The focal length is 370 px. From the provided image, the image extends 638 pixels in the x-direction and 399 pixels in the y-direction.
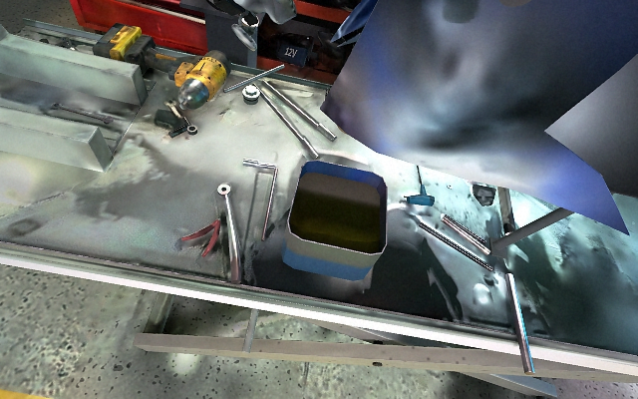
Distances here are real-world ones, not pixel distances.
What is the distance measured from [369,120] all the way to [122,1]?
1758mm

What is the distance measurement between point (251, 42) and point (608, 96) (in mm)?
531

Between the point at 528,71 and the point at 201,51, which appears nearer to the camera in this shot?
the point at 528,71

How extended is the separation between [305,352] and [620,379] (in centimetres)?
71.2

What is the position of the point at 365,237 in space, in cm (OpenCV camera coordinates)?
(7.7, 6.4, 62.0)

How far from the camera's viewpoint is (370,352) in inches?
37.26

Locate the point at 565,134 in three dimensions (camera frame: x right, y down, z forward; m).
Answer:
(0.276, -0.073, 0.419)

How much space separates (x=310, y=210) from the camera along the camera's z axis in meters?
0.631

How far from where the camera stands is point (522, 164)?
1.350 feet

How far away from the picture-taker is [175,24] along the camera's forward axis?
69.06 inches

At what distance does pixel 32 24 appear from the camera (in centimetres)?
89.8

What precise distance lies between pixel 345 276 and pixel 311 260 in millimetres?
73

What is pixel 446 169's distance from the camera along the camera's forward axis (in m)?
0.479

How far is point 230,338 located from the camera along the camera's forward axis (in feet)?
3.541

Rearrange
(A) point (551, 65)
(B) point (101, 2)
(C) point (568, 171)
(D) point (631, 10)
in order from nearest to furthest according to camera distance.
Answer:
(D) point (631, 10) → (A) point (551, 65) → (C) point (568, 171) → (B) point (101, 2)

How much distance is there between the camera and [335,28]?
217.2cm

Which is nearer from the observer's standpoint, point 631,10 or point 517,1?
point 517,1
